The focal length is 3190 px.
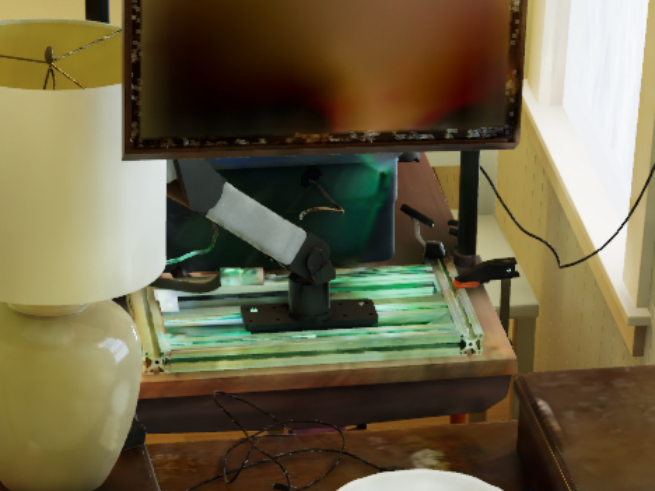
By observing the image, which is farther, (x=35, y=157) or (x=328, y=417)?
(x=328, y=417)

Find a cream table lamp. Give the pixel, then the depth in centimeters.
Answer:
(48, 395), 389.6 centimeters

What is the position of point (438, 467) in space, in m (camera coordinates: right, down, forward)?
(0.152, 0.304, 4.355)

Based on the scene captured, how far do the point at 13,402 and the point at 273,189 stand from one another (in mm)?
1085

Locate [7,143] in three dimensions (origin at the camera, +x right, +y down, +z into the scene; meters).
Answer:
(-0.375, -0.120, 3.746)

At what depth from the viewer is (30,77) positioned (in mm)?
4004

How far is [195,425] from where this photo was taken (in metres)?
4.686

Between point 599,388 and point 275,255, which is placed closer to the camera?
point 599,388

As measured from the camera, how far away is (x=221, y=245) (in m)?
4.942

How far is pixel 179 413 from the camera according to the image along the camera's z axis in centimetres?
467.3

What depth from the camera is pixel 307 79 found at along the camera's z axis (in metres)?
3.679

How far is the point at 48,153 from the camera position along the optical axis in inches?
147.44

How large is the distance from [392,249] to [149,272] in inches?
46.08

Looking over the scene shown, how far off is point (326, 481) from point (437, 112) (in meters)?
0.770

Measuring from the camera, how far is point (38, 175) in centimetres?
375.4

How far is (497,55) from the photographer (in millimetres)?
3704

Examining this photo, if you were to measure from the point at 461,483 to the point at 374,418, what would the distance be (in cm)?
50.2

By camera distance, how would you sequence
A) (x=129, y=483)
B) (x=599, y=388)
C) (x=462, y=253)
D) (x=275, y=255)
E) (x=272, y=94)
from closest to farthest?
(x=272, y=94) → (x=129, y=483) → (x=599, y=388) → (x=275, y=255) → (x=462, y=253)

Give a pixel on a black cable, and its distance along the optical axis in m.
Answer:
(286,488), 4.277 m
